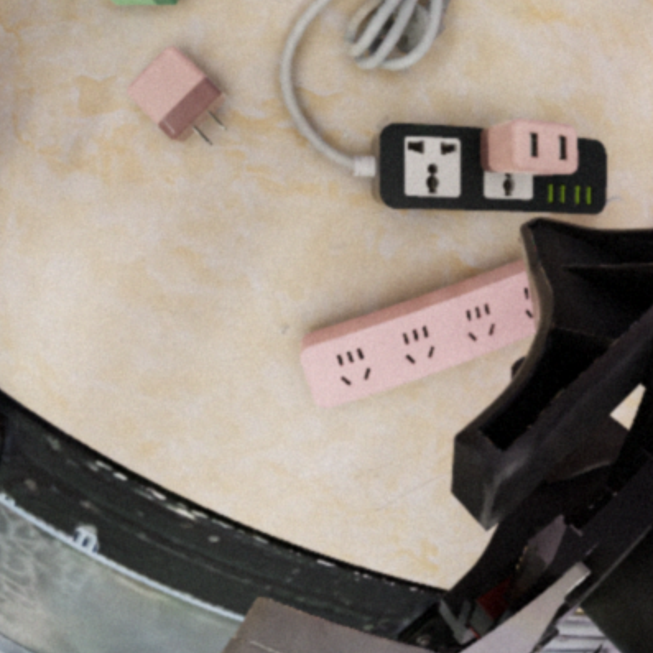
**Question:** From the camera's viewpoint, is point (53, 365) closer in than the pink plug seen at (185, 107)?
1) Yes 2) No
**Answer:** 2

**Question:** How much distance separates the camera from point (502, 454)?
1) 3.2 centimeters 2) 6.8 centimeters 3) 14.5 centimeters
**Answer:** 2

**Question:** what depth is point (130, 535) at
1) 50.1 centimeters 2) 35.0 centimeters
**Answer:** 2

